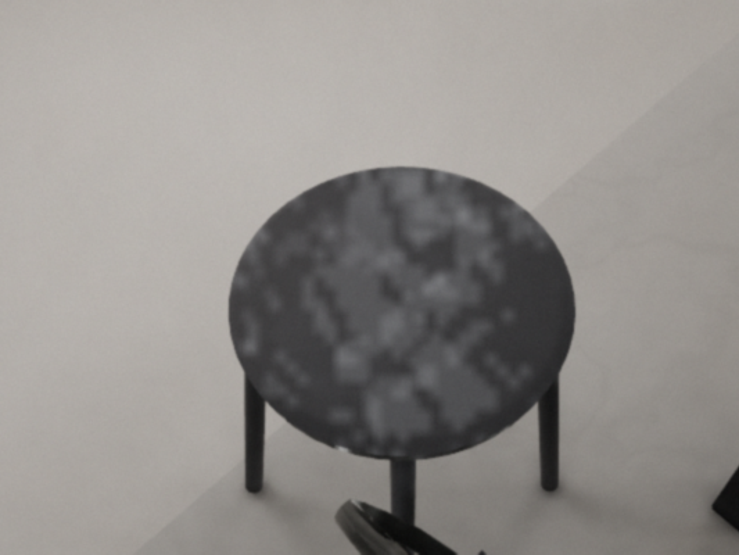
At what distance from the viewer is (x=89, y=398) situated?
4.501 ft

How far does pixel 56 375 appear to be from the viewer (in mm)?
1396

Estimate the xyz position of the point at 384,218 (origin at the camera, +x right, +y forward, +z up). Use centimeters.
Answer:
(1.5, 95.6, 5.9)

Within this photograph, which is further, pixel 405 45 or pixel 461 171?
pixel 405 45

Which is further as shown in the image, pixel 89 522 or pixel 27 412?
pixel 27 412

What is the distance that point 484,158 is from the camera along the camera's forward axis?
1.61m

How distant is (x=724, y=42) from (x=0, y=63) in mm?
1341

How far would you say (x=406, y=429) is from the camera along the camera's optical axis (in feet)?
2.70

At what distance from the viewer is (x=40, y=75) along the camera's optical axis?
176.0 cm

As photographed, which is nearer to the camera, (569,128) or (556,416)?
(556,416)

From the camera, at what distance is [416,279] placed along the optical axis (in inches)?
35.90

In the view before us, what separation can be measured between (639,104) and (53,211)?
40.06 inches

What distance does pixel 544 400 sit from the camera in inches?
41.76

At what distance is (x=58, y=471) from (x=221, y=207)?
0.49 meters

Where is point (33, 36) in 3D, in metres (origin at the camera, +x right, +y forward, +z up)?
(-0.634, 1.821, 0.455)

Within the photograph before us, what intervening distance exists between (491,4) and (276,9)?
1.361ft

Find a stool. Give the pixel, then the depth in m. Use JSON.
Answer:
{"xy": [323, 308], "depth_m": 0.896}

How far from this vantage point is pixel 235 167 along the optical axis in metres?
1.62
